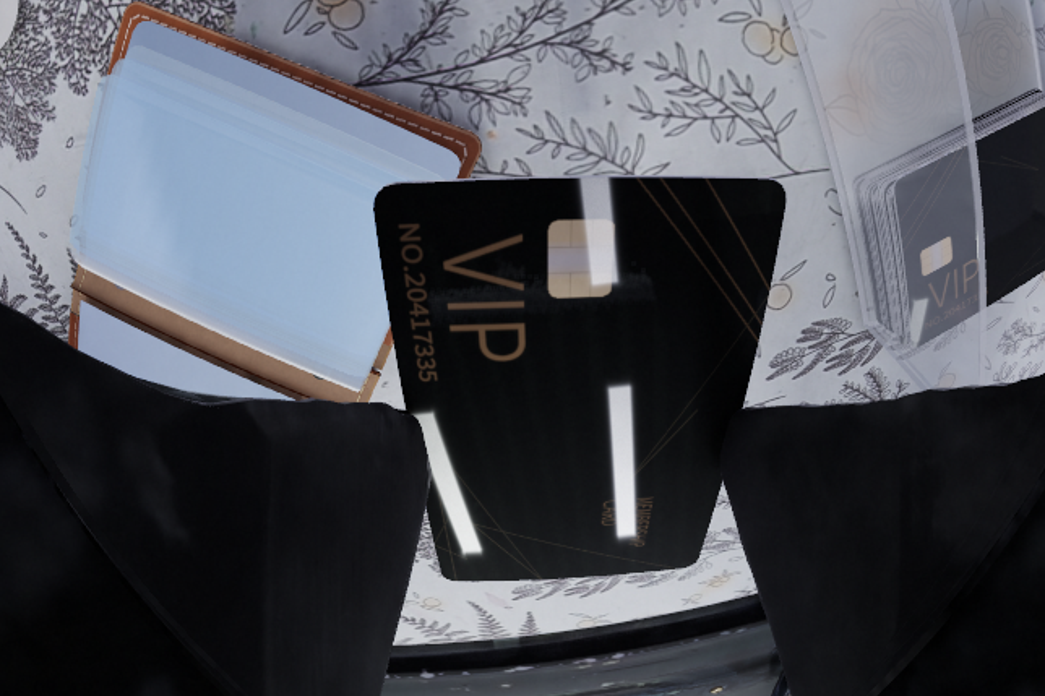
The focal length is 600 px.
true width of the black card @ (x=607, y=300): 0.05 metres.
